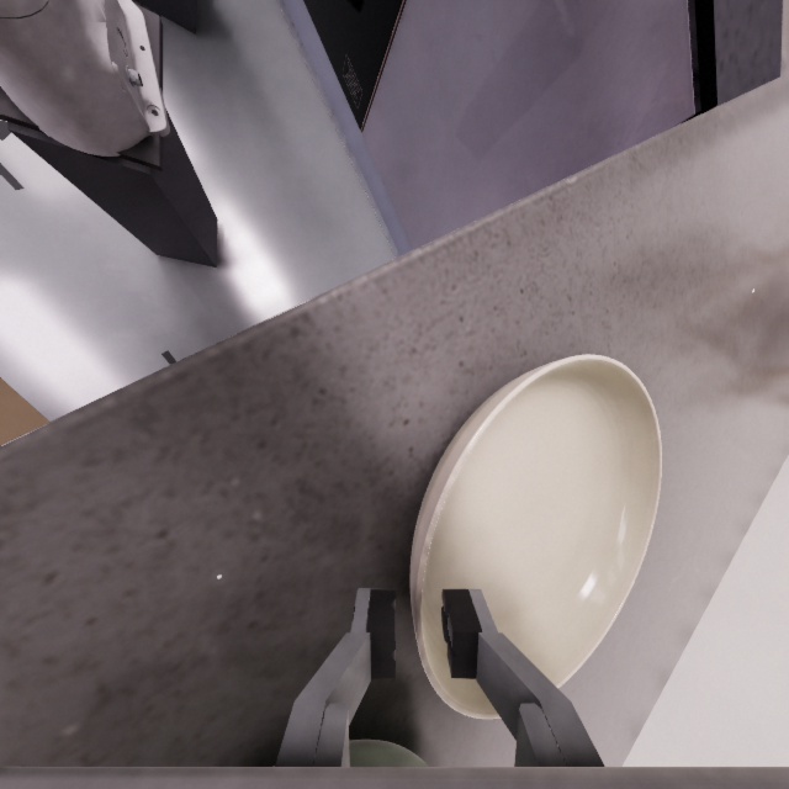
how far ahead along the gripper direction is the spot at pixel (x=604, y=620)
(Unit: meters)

Looks like 0.060 m.

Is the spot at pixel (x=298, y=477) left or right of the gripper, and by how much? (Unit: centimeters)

4.8 cm to the left to line up with the spot at pixel (x=298, y=477).

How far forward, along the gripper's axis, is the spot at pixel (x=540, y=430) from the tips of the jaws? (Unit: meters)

Something like 0.060 m.

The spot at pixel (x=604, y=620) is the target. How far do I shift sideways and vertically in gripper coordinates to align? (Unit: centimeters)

To line the gripper up with the spot at pixel (x=604, y=620) in its own frame, it should move 13.5 cm to the right and 8.2 cm down.

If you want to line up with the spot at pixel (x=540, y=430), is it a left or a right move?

It's right for the spot at pixel (x=540, y=430).

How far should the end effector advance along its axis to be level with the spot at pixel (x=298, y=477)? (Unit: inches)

It's 0.3 in.

